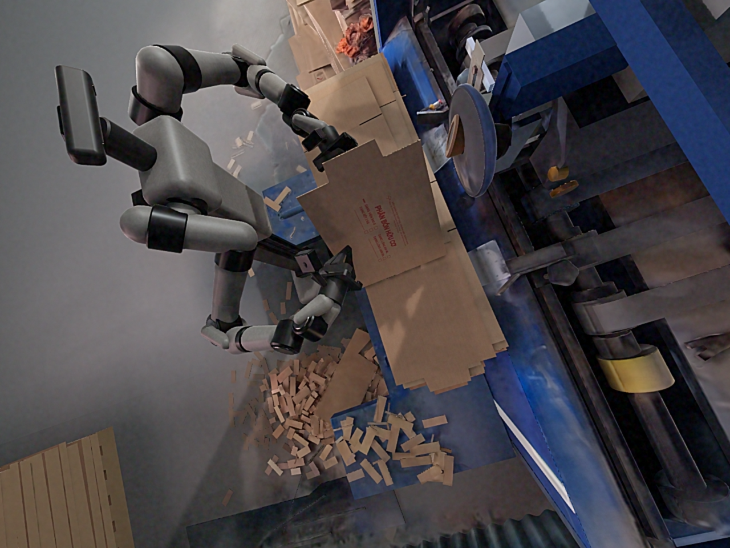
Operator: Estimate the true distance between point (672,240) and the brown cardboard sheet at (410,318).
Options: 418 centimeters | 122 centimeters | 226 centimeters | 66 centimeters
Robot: 66 centimeters
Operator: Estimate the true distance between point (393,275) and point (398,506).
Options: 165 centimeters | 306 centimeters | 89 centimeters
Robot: 165 centimeters
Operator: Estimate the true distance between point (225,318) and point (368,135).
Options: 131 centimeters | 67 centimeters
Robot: 67 centimeters
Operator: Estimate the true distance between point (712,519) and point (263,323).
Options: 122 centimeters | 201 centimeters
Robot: 201 centimeters
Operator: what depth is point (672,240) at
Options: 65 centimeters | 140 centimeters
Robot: 65 centimeters
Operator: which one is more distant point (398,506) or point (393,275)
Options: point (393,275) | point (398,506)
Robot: point (398,506)
